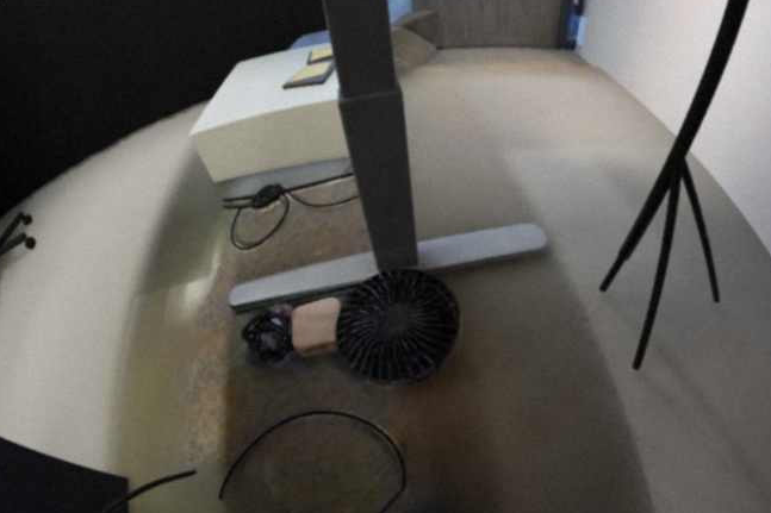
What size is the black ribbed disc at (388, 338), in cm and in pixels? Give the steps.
Actual span ~ 20.4 cm
Opposite edges: (354, 373), (444, 282)
Apparent span = sqrt((444 - 354)**2 + (373 - 282)**2) = 128 px
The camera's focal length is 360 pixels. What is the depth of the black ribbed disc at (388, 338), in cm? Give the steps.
Distance = focal length * actual span / apparent span = 360 * 20.4 / 128 = 57.4 cm
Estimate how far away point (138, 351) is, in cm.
65.0
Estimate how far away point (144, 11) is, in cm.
78.0
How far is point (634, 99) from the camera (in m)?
1.125
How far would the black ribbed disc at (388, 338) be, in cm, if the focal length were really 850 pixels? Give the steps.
Distance = focal length * actual span / apparent span = 850 * 20.4 / 128 = 135.5 cm
